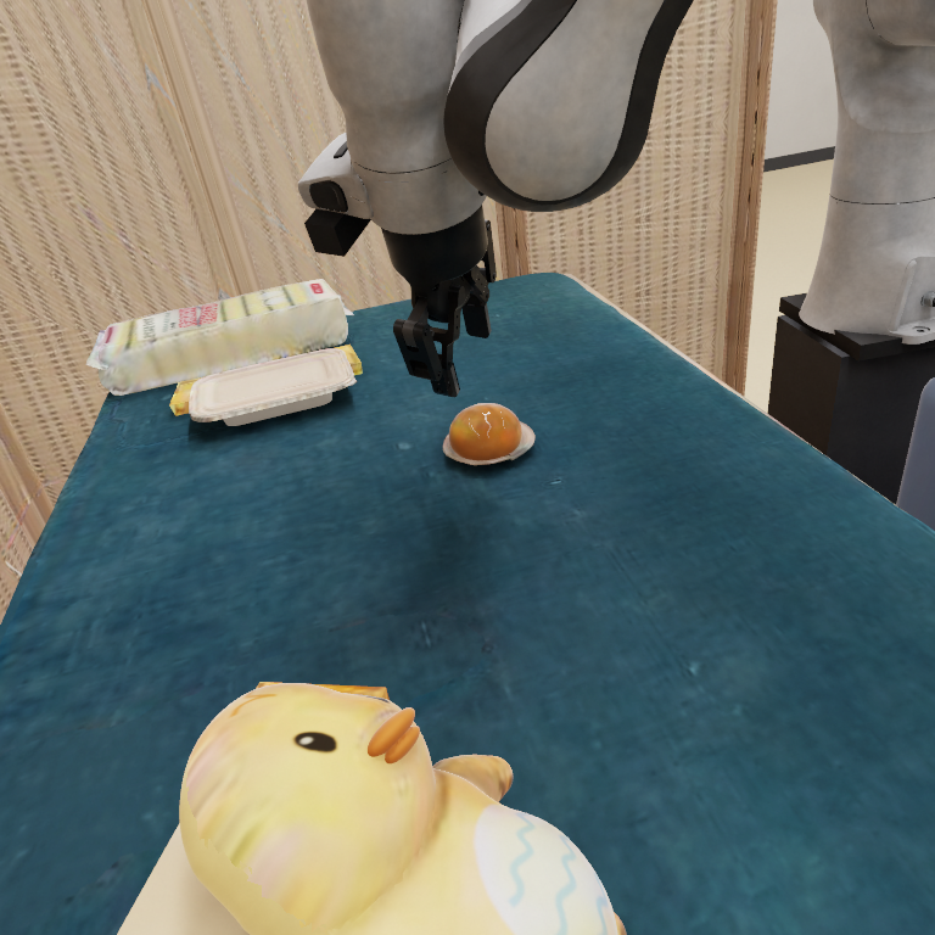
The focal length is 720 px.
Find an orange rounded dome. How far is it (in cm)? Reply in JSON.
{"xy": [487, 443], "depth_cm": 67.3}
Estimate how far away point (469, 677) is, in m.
0.469
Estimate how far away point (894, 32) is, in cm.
67.4
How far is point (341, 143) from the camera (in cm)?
51.5
